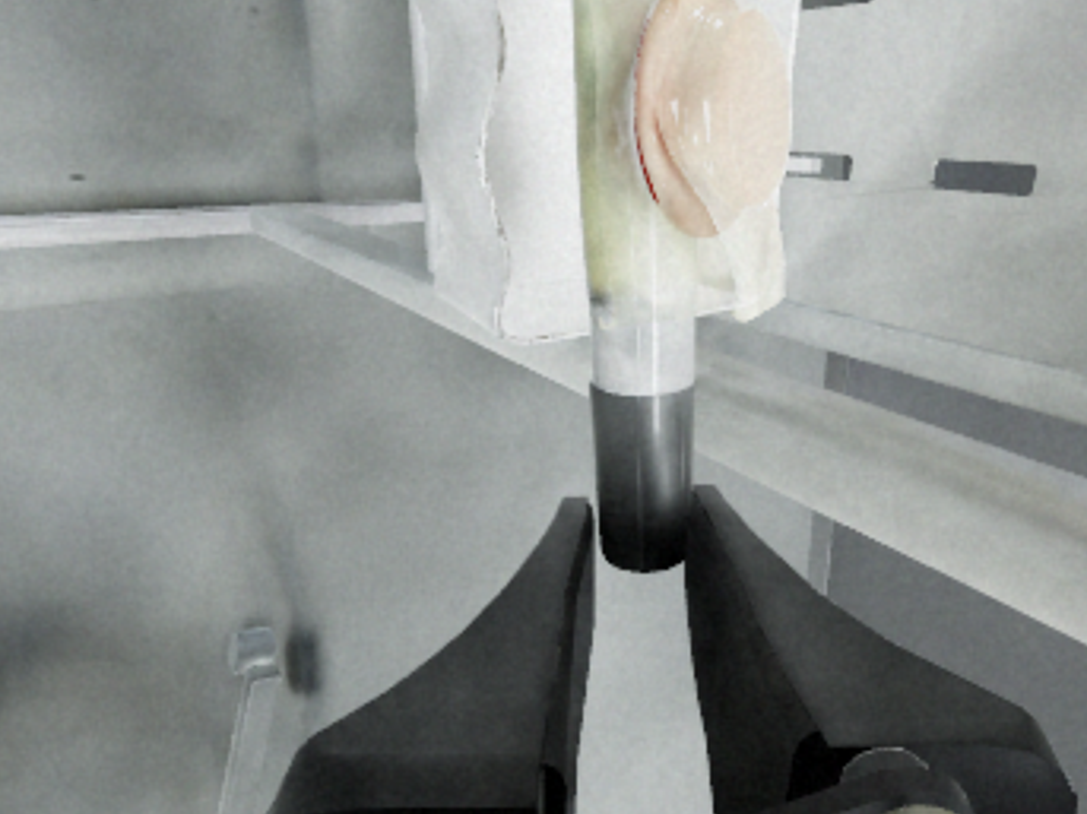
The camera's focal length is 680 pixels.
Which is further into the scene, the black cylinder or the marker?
black cylinder
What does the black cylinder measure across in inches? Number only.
0.6
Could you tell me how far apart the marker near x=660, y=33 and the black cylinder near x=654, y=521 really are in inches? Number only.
2.6
